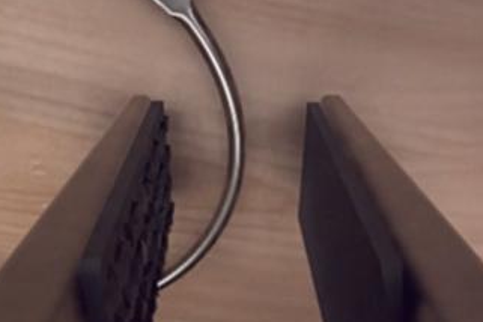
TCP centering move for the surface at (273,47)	0.7 centimetres right, then 1.9 centimetres up.
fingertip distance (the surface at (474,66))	4.9 centimetres.
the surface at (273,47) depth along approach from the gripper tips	0.9 centimetres.
